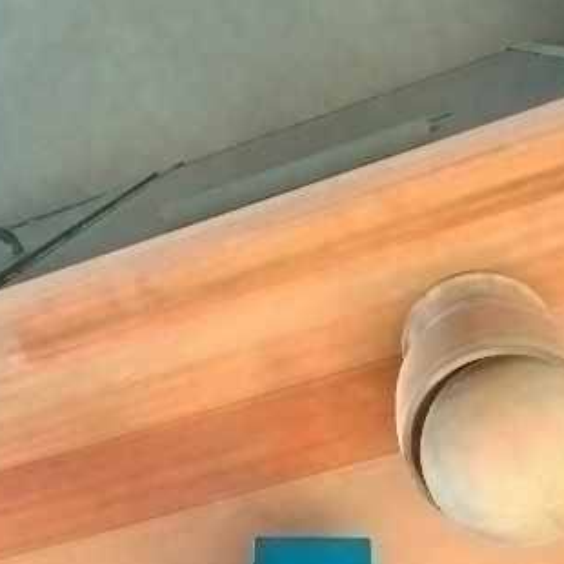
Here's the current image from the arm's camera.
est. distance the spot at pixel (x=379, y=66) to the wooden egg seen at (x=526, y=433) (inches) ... 24.2
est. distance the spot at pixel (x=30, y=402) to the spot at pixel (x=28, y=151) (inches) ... 23.3
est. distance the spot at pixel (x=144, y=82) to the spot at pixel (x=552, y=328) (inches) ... 25.2
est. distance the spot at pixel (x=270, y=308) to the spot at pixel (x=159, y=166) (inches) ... 22.6
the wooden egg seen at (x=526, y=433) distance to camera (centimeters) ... 14.9
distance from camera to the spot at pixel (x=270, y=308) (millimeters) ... 227
